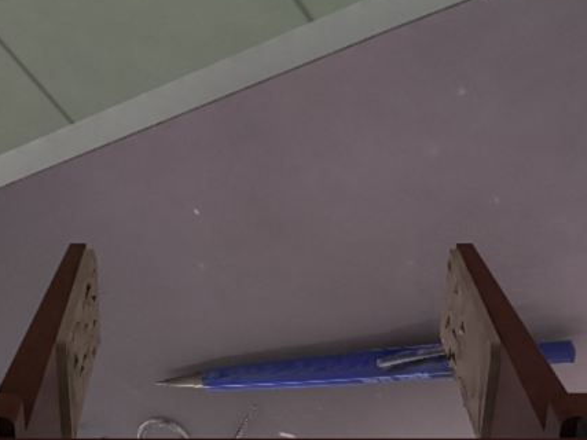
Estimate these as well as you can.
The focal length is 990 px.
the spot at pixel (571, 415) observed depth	14.9 cm
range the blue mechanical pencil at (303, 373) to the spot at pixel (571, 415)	16.0 cm
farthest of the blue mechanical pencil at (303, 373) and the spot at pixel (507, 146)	the blue mechanical pencil at (303, 373)
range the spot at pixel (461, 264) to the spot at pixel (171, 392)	16.2 cm
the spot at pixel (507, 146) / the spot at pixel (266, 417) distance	14.7 cm
